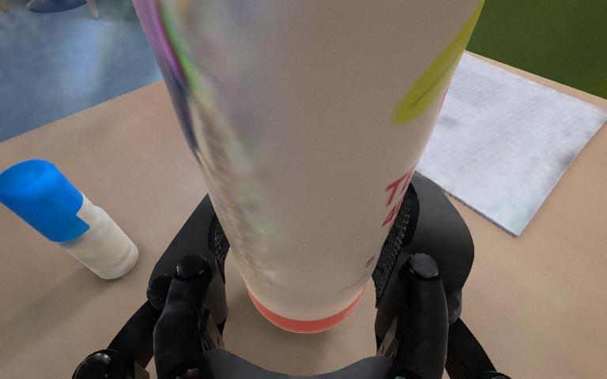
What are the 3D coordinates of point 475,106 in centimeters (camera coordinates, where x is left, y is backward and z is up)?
(-17.2, -29.7, 8.3)

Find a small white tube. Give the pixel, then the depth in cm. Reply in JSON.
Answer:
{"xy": [108, 260], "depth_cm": 17.1}

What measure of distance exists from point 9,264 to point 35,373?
8.0 centimetres

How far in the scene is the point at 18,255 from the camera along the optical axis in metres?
0.195

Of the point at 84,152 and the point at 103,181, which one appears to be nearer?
the point at 103,181

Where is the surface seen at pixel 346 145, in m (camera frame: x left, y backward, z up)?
(-0.007, -0.048, 0.007)

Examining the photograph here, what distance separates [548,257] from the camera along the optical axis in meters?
0.194

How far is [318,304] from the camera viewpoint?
0.106m

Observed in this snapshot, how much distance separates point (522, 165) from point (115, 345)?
29.1 centimetres

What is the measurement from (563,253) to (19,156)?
1.394 feet

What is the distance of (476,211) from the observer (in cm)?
21.8

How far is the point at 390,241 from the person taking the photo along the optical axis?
0.110 meters

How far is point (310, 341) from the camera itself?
0.531 feet

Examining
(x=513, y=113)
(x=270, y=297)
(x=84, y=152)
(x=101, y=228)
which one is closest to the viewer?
(x=270, y=297)

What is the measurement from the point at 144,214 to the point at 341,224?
0.194m

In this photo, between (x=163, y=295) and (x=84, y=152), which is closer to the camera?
(x=163, y=295)

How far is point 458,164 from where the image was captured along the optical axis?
0.245 metres

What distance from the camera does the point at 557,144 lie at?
0.262m
